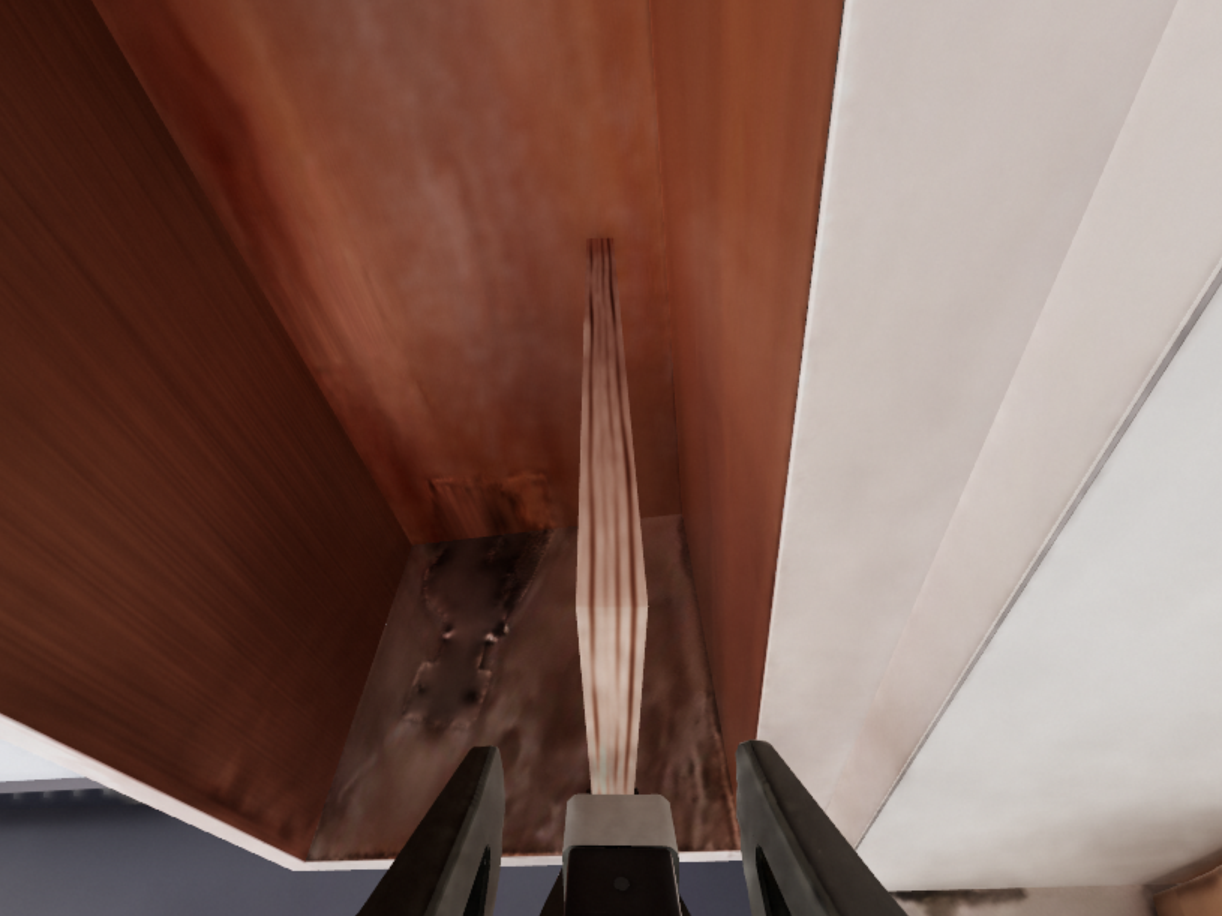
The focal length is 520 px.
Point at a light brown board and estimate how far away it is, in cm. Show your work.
Pixel: (615, 529)
Edge pixels: (578, 515), (638, 515)
Apparent size = 638 - 578 = 60 px
Actual size ~ 1.6 cm
Depth = focal length * actual size / apparent size = 520 * 1.6 / 60 = 13.9 cm
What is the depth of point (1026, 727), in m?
0.145
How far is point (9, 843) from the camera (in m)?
1.119
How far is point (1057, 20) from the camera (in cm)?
6.2
